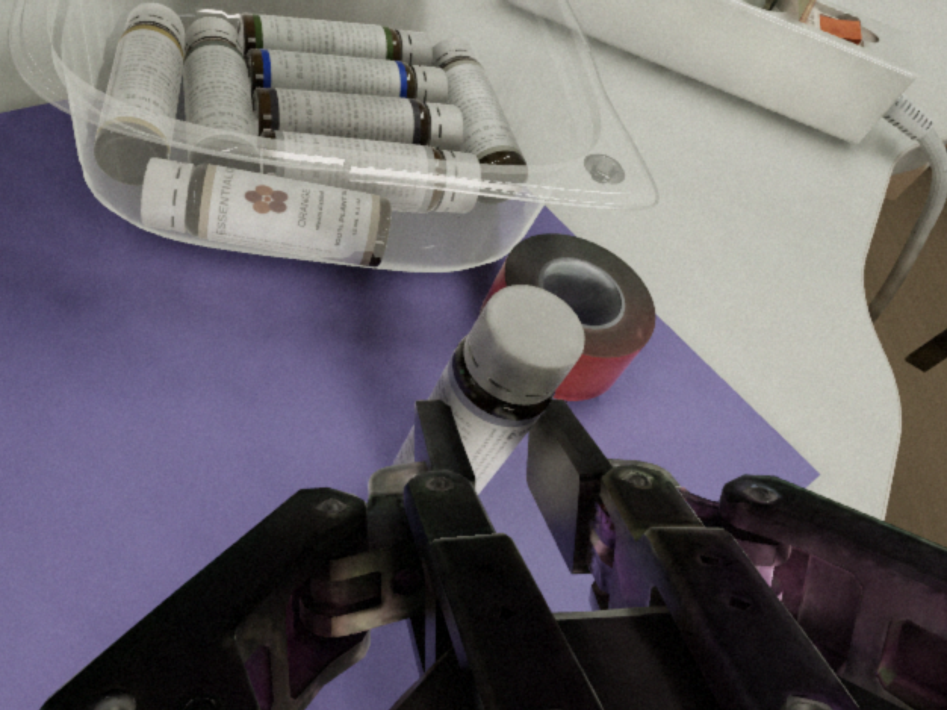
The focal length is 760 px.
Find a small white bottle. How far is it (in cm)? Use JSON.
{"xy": [502, 404], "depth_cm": 15.7}
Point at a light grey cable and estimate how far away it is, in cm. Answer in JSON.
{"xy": [928, 215], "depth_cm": 41.2}
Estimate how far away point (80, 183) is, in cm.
25.6
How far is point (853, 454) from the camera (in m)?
0.268
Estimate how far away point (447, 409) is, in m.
0.165
